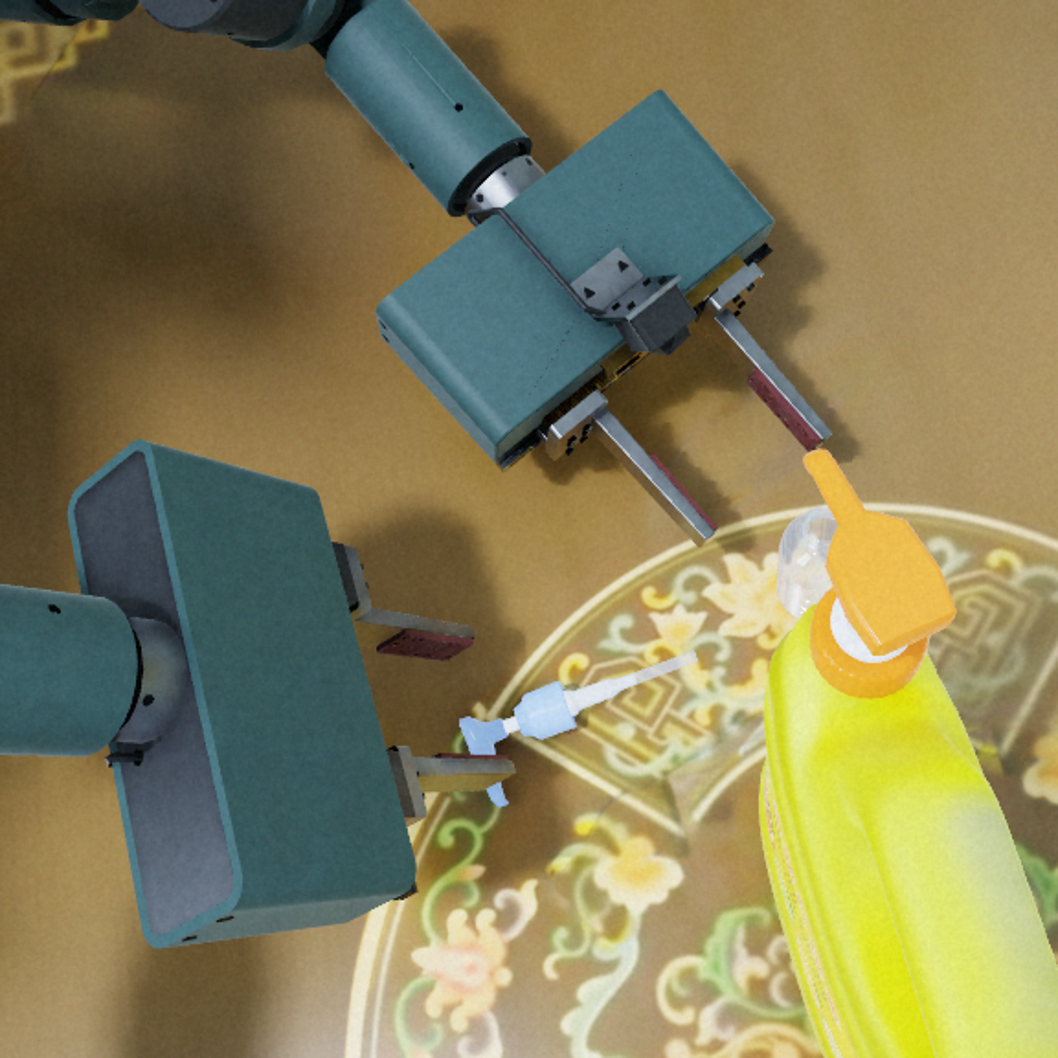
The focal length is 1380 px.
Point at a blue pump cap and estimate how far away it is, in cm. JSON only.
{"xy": [555, 717], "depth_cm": 56.6}
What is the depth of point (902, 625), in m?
0.33
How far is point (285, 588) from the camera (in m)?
0.46
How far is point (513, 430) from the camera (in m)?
0.54
